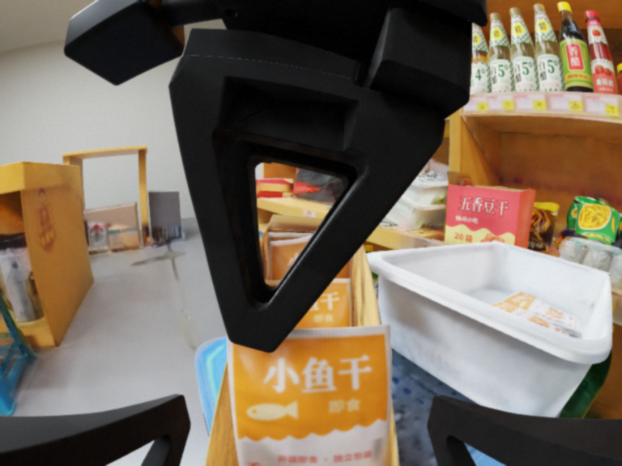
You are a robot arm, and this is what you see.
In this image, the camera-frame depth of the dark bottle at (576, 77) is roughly 30.3 centimetres.
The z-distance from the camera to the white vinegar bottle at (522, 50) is 38.5 centimetres.
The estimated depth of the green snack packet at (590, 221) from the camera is 35.0 centimetres.
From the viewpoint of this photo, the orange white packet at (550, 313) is 27.1 centimetres away.
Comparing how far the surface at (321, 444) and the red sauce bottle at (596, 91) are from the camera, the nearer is the surface at (321, 444).
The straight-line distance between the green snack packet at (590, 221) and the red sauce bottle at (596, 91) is 25.4 centimetres.
